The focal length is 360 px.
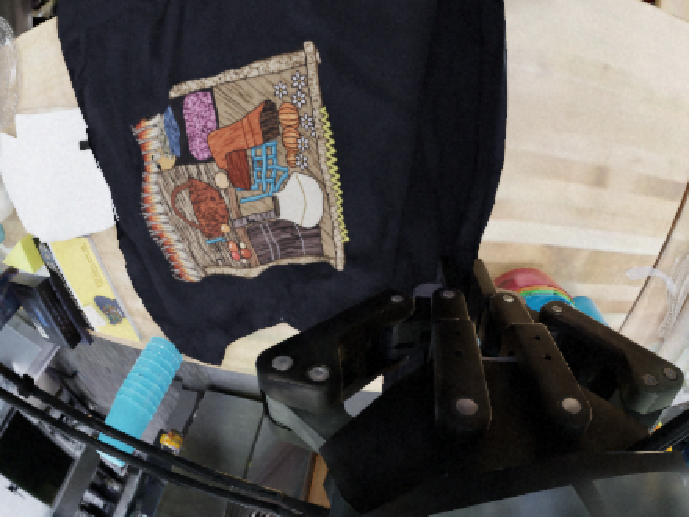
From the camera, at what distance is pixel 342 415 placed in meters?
0.082

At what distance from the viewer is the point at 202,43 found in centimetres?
28.7

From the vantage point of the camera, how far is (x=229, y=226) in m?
0.402

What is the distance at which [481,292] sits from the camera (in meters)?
0.129

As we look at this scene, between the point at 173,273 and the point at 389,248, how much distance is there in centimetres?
32.1

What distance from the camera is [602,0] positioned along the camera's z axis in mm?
201

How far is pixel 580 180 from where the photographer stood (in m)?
0.308

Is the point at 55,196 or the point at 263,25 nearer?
the point at 263,25

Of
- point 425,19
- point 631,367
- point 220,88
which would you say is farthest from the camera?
point 220,88

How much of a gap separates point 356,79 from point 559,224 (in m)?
0.265

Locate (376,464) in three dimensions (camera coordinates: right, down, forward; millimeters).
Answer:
(5, 41, 62)

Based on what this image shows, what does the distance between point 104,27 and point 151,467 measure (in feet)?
1.392

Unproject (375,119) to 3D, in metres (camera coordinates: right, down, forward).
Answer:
(0.023, -0.114, 0.277)

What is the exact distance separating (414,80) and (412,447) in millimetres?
250

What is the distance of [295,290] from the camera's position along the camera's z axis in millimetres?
437

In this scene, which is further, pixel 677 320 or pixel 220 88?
pixel 677 320

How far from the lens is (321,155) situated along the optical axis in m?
0.320
